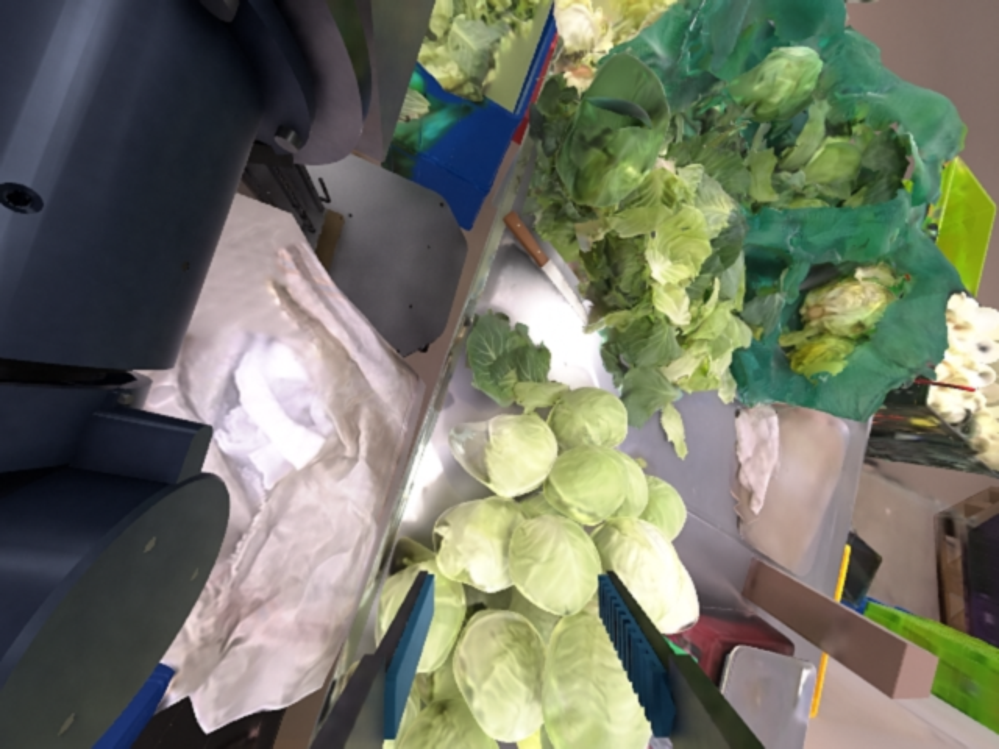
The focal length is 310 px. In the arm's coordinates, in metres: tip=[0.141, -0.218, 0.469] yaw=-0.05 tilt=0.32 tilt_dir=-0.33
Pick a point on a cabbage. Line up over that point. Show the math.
Cabbage: pixel (512, 461)
Where the gripper would land: (430, 427)
Gap right in the image ≈ 0.098 m
Gap up in the image ≈ -0.029 m
Image right, in the arm's axes = (cos(yaw), sin(yaw)) = (cos(-0.05), sin(-0.05)) = (0.999, -0.050)
Image up, in the arm's axes = (-sin(yaw), cos(yaw)) = (0.050, 0.999)
Move = gap right · image right + gap up · image up = 0.098 · (0.999, -0.050) + (-0.029) · (0.050, 0.999) = (0.096, -0.034) m
Goal = tip + move = (0.141, -0.218) + (0.096, -0.034) = (0.237, -0.252) m
Distance to move = √(0.096² + (-0.034)²) = 0.102 m
Lined up before the move (within 0.02 m)? 0.102 ≥ 0.02, so no
